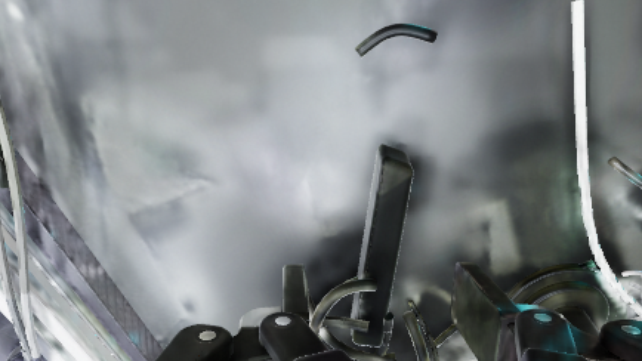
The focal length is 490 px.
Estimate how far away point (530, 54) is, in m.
0.236
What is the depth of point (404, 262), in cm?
30.1
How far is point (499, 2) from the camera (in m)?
0.225
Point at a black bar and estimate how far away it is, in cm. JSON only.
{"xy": [391, 219], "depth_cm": 25.7}
